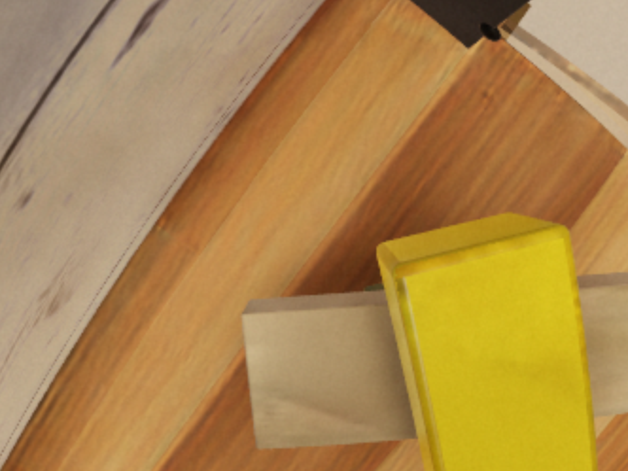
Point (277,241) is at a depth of nineteen centimetres.
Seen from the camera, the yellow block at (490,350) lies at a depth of nine centimetres.
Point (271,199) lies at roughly nineteen centimetres from the camera.
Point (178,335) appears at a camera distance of twenty centimetres.
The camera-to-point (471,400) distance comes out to nine centimetres.
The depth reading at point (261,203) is nineteen centimetres.
